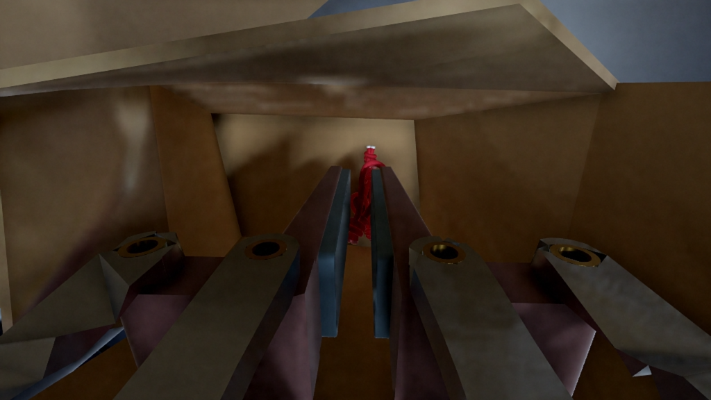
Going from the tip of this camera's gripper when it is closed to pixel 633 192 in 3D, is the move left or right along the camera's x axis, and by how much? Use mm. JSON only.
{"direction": "right", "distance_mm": 55}

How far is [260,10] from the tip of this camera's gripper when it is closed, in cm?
9.6

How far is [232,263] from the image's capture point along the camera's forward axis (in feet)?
0.133

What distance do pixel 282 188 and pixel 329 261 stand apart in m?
0.143

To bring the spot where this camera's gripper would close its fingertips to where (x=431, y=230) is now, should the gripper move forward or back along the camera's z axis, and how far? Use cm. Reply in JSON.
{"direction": "forward", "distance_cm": 5.8}

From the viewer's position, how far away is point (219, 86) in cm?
9.5

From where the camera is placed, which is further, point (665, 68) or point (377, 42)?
point (665, 68)

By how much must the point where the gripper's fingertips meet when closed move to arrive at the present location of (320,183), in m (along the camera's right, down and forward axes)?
(-0.012, -0.003, -0.021)

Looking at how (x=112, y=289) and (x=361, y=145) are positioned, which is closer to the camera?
(x=112, y=289)

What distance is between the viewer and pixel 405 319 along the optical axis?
0.043 m

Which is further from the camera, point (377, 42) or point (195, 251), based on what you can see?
point (195, 251)

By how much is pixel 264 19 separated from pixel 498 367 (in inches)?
6.35

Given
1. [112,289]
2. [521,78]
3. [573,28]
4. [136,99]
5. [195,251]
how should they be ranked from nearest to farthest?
[112,289], [521,78], [136,99], [195,251], [573,28]

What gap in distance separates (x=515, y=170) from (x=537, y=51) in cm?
5.3

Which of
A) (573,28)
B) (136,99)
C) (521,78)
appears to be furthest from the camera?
(573,28)

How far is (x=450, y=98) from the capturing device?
0.088 metres

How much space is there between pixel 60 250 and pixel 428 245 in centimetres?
8.3

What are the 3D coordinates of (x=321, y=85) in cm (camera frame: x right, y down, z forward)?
(-0.9, -3.1, 8.2)

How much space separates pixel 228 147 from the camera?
7.36 inches

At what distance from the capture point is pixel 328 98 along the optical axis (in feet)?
0.338

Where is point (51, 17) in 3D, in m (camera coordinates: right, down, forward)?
(-0.086, -0.052, 0.086)

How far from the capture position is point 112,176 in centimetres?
8.0

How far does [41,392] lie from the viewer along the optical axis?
72 mm

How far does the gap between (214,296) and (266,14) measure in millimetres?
144

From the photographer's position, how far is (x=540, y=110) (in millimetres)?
84

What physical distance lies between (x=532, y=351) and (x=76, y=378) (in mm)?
106

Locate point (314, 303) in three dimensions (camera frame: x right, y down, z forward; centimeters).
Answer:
(-0.7, 1.7, 5.0)
